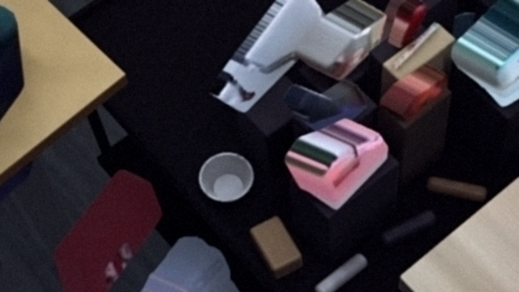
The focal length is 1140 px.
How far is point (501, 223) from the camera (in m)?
1.404
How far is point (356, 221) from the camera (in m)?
1.660
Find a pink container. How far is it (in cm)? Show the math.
Position in the image: (339, 155)
Edges: (302, 188), (364, 127)
Apparent size = sqrt((364 - 302)^2 + (188 - 127)^2) = 87 px
Actual size: about 11.9 cm
Depth = focal length * actual size / apparent size = 1140 * 11.9 / 87 = 155.9 cm
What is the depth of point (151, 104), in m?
1.872
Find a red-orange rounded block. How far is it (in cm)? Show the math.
Position in the image: (412, 89)
Edges: (392, 110), (441, 71)
Apparent size = sqrt((441 - 392)^2 + (110 - 71)^2) = 63 px
Actual size: about 8.8 cm
Depth = focal length * actual size / apparent size = 1140 * 8.8 / 63 = 159.2 cm
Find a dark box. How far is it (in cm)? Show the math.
Position in the image: (319, 227)
Edges: (294, 225), (396, 198)
Apparent size = sqrt((396 - 294)^2 + (225 - 198)^2) = 106 px
Actual size: about 15.7 cm
Depth = focal length * actual size / apparent size = 1140 * 15.7 / 106 = 168.8 cm
